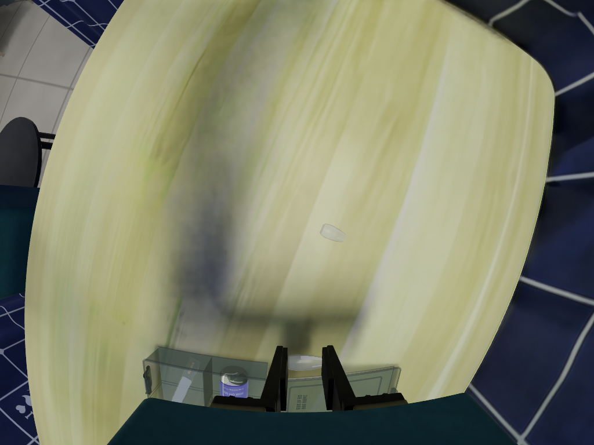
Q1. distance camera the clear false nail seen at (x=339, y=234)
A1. I'd estimate 0.266 m.

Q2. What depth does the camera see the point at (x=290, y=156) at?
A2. 0.266 m, roughly.

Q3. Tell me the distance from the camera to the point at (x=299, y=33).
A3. Estimated at 0.260 m.

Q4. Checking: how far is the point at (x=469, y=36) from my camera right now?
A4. Approximately 0.260 m.

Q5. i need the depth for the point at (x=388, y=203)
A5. It's roughly 0.268 m from the lens.

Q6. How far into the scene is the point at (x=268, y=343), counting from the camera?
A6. Approximately 0.272 m.

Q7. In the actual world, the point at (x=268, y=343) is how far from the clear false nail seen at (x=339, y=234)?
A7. About 0.130 m, straight-line.

